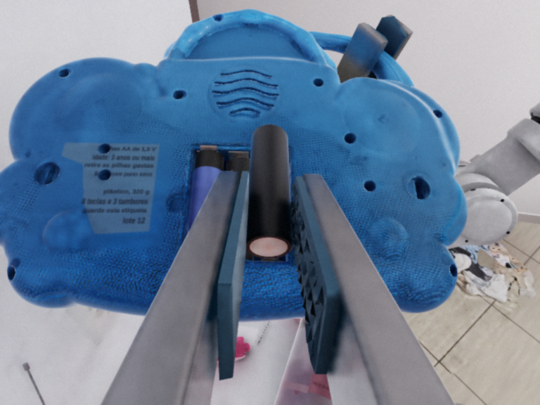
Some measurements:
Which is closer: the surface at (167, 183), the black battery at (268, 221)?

black battery at (268, 221)

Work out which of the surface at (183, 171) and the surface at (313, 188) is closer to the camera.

surface at (313, 188)

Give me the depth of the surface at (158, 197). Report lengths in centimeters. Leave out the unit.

13.8

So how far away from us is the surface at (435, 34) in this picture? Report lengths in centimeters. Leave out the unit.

126.2

